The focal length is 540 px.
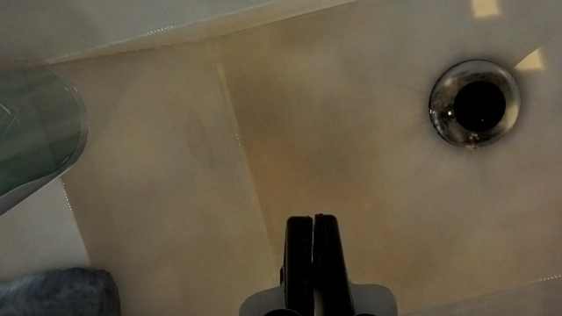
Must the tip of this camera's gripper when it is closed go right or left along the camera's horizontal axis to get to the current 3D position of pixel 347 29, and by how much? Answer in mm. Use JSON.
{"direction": "right", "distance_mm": 41}

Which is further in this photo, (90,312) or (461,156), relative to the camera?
(461,156)

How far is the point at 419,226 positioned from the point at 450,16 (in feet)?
0.561

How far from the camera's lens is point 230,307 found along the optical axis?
41.1cm

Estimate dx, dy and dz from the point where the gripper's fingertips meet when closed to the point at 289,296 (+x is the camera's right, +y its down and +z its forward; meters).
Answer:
(-0.007, 0.007, -0.033)

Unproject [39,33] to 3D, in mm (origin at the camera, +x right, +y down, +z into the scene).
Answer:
(-129, -66, 288)

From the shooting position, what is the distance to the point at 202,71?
1.323ft

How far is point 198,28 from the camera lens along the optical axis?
1.048ft

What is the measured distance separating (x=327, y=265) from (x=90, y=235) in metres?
0.222

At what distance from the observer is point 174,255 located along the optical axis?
0.370 m

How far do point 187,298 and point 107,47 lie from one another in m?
0.180

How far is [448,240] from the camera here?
1.486ft

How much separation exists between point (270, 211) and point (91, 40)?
8.21 inches

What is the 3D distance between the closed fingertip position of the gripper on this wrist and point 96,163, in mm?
204

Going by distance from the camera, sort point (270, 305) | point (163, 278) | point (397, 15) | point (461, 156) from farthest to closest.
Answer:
point (461, 156) > point (397, 15) > point (163, 278) > point (270, 305)

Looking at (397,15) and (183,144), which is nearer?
(183,144)

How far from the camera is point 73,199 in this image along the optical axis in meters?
0.311

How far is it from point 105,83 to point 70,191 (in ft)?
0.232

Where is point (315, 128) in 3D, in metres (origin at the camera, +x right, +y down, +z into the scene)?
(0.028, -0.023, 0.430)

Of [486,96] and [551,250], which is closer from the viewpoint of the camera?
[486,96]

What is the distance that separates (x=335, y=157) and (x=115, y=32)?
0.209 metres

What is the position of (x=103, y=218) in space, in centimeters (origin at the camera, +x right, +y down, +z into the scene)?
(-10.8, 3.6, 32.6)

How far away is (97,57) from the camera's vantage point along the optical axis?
0.330m

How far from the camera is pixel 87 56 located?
0.318 m

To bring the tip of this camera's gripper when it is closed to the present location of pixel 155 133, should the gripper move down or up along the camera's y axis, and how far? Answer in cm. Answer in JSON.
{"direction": "up", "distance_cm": 4.2}

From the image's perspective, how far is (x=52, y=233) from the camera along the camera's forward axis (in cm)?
31.4

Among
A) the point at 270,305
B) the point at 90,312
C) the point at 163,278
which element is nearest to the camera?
the point at 270,305
